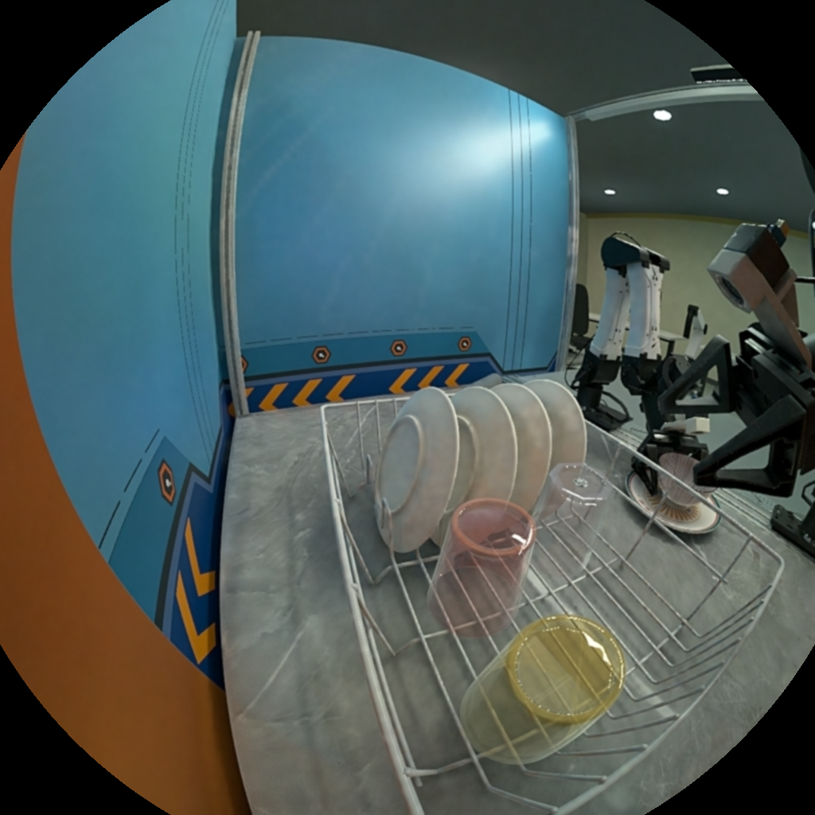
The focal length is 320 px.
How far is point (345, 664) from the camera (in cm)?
20.5
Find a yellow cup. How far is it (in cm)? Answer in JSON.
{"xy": [554, 671], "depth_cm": 11.0}
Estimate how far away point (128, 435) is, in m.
0.183
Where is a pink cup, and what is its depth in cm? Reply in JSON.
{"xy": [487, 587], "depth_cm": 18.9}
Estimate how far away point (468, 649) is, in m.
0.221
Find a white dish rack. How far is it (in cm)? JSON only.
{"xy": [380, 713], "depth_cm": 9.5}
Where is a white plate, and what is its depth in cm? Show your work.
Pixel: (420, 443)
Edge pixels: (399, 552), (433, 386)
Size in pixels = √((433 − 399)² + (552 − 386)²) = 169 px
Physical size ≈ 17.3 cm
Distance = focal length × physical size / size in pixels = 320 × 17.3 / 169 = 32.8 cm
